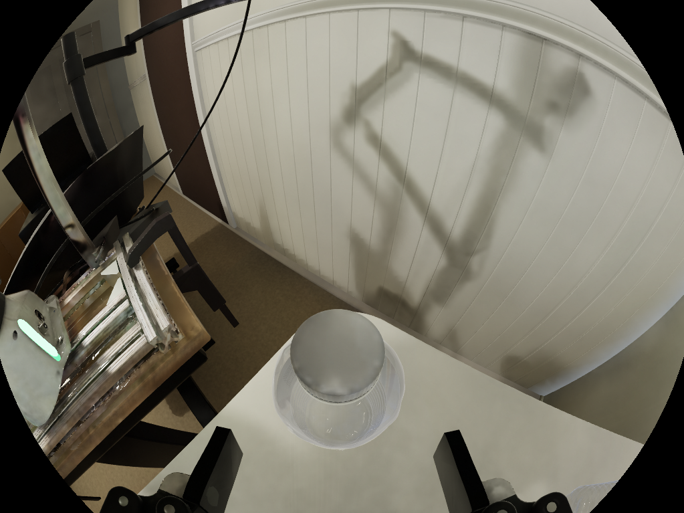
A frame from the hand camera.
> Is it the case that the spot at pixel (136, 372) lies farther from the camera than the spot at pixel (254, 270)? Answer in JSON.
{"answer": false}
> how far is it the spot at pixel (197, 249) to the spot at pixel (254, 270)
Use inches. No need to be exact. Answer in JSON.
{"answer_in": 19}
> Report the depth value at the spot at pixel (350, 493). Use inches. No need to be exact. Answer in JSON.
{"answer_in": 6}
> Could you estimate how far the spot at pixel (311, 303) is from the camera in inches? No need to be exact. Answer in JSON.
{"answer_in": 46}
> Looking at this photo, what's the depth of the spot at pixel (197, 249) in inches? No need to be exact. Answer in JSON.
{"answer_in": 56}
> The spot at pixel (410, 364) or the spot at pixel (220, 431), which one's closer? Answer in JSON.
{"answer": "spot at pixel (220, 431)"}
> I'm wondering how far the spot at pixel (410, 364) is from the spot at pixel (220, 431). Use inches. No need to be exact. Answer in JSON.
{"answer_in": 9}
